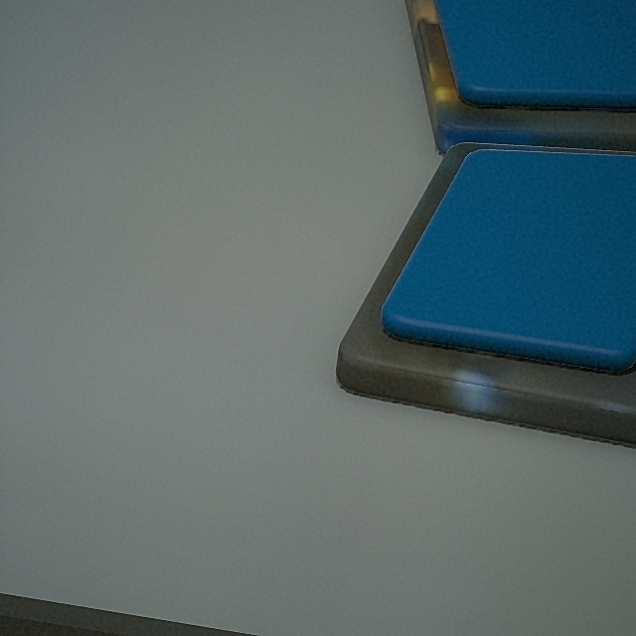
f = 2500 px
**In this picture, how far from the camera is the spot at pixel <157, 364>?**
About 0.752 m.

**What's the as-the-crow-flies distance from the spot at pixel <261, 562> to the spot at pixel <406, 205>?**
Roughly 0.186 m.

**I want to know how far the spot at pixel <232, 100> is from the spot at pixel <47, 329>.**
roughly 0.148 m

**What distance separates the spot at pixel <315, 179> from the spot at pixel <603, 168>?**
Somewhere around 0.096 m.

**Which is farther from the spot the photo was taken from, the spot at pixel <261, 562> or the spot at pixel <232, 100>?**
My answer is the spot at pixel <232, 100>.

